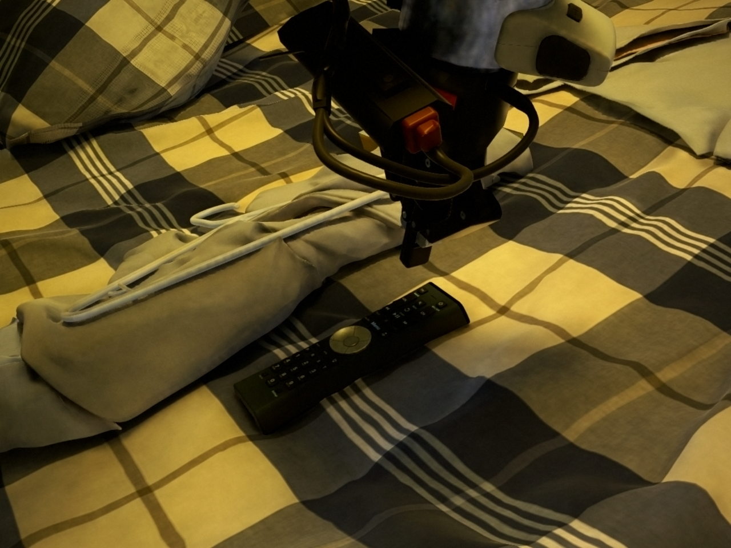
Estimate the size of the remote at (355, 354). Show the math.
Real size ≈ 18.7 cm
Opposite edges: (247, 411), (459, 301)
Apparent size = √((459 − 247)² + (411 − 301)²) = 239 px
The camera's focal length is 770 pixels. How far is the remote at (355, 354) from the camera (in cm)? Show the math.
Distance = focal length × real size / apparent size = 770 × 18.7 / 239 = 60.2 cm
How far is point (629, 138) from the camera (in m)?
0.827
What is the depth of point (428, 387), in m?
0.567
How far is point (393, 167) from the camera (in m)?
0.376
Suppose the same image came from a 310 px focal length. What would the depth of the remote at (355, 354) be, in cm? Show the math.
Distance = focal length × real size / apparent size = 310 × 18.7 / 239 = 24.3 cm
